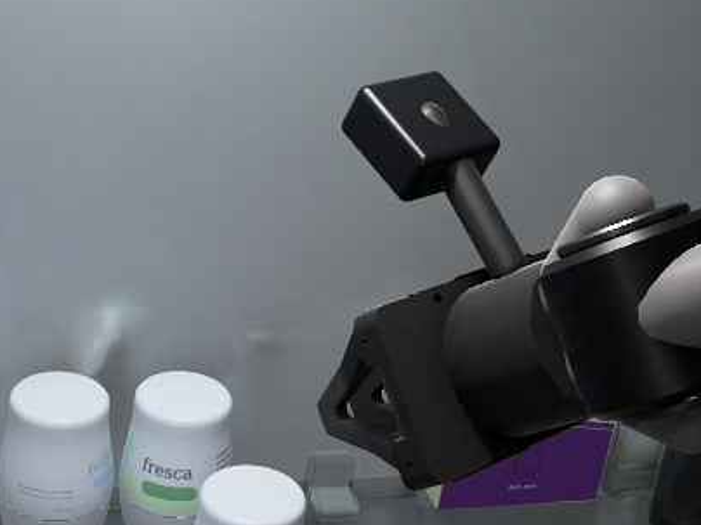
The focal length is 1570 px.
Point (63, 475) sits 712 millimetres from the camera.
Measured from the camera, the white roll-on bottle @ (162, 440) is 722 millimetres away.
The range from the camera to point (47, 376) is 733 millimetres.
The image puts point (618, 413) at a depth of 461 millimetres.
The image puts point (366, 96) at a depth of 563 millimetres.
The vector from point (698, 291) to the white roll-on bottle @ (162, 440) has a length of 343 millimetres.
